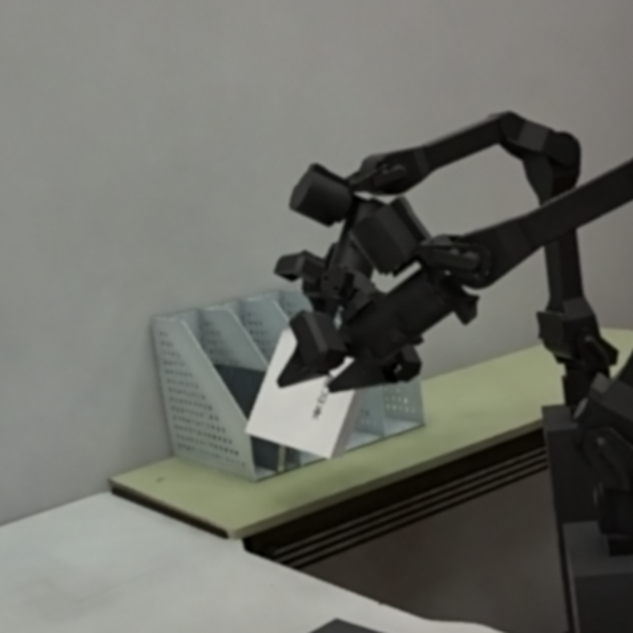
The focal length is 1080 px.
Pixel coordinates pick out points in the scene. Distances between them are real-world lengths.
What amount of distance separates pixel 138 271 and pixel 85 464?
12.59 inches

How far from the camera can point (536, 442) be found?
5.735 feet

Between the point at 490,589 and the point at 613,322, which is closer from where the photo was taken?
the point at 490,589

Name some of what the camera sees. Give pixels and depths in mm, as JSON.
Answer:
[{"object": "desk file rack", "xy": [190, 342], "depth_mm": 1676}]

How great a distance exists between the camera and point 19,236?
1642mm

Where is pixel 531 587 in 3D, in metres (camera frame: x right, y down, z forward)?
(0.465, 0.586, 2.339)

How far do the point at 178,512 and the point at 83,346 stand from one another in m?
0.339

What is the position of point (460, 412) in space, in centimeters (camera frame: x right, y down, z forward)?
(24.5, 16.4, 183.7)

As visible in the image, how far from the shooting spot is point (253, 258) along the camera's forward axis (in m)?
1.890

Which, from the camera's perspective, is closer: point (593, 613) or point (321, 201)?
point (593, 613)

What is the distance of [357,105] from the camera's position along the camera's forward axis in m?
2.011

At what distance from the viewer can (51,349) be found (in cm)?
167.8

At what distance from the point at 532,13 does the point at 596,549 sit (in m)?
1.486

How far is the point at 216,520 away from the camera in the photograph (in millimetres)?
1455

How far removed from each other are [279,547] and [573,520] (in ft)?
1.680

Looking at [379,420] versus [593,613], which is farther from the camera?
[379,420]

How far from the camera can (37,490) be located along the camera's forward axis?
1.674 m

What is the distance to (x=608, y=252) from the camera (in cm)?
244.7
